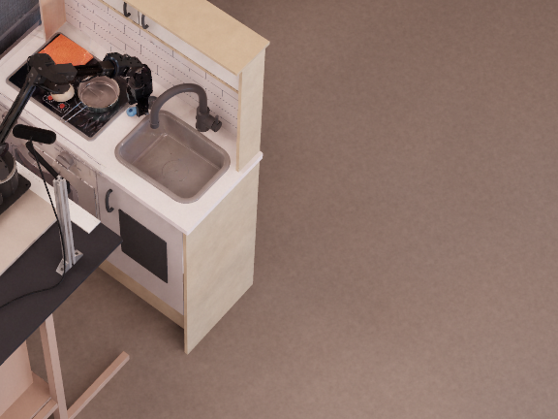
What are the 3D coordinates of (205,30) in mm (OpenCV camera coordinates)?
(-158, -386, 3725)

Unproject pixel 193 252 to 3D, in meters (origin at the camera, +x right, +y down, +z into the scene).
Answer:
(-0.204, 0.102, 4.102)

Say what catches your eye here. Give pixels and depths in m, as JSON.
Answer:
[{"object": "silver metal pan", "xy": [102, 87], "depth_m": 4.158}]

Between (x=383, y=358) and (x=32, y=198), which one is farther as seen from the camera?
(x=383, y=358)

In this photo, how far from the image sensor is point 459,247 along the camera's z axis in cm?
471.4

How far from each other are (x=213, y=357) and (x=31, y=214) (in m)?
0.771

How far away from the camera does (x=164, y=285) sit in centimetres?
428.9

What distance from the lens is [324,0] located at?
5.151 m

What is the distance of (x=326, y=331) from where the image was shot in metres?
4.562

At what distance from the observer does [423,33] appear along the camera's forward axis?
5.100 meters

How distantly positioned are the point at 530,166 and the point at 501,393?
2.369 ft

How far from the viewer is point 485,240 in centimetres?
473.1

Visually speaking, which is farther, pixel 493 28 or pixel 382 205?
pixel 493 28

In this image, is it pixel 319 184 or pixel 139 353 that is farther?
pixel 319 184

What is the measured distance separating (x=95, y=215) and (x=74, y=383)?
0.481 metres

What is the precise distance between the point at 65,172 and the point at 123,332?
1.803 feet

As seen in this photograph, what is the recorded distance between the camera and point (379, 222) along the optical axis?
15.573 ft

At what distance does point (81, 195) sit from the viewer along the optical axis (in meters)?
4.223
